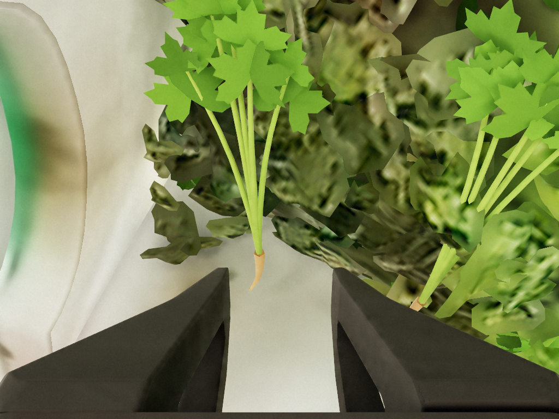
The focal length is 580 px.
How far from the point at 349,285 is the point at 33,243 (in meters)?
0.12

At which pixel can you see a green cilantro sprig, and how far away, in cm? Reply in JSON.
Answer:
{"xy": [253, 48], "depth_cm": 15.5}

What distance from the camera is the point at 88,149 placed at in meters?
0.18

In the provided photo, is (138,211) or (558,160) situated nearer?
(558,160)

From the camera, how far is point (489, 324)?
212 millimetres

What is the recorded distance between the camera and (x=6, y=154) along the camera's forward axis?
0.635 feet

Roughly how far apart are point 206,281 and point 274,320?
12.8 cm

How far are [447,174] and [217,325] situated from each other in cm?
9.4

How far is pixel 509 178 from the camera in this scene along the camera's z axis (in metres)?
0.17

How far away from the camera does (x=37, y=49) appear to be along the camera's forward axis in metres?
0.15

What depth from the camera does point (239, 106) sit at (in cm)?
17.2

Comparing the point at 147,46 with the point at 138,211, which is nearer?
the point at 147,46

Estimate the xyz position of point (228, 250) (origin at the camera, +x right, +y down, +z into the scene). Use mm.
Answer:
(-24, 19, 271)

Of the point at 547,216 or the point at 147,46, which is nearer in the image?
the point at 547,216

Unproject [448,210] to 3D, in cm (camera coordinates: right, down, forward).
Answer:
(5.2, 0.0, 18.0)

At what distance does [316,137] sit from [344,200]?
29 mm

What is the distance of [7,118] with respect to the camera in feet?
0.58

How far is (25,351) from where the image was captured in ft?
0.67
